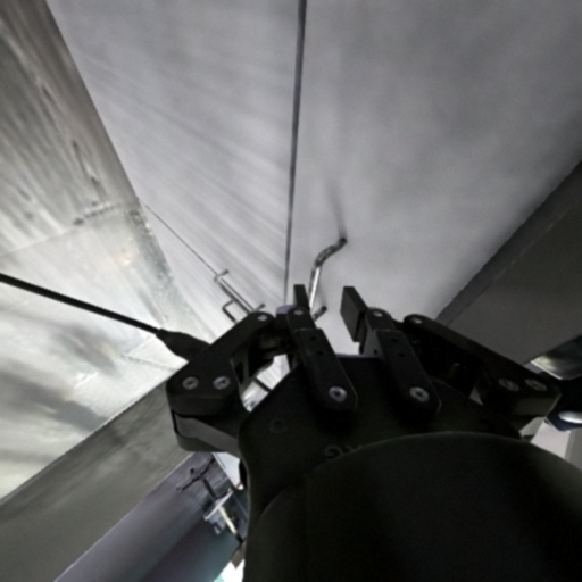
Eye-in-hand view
Comparing how far the point at (388, 232) and the point at (579, 36) are from the camera, the farther is the point at (388, 232).
The camera's distance to the point at (38, 233) comes out to 635 mm.
The estimated depth of the point at (30, 482) from the camera is 1140 mm.
Seen from the camera, the point at (284, 430) lies at a depth of 69 mm.
Seen from the camera, of the point at (130, 399) and the point at (531, 364) the further one is the point at (130, 399).
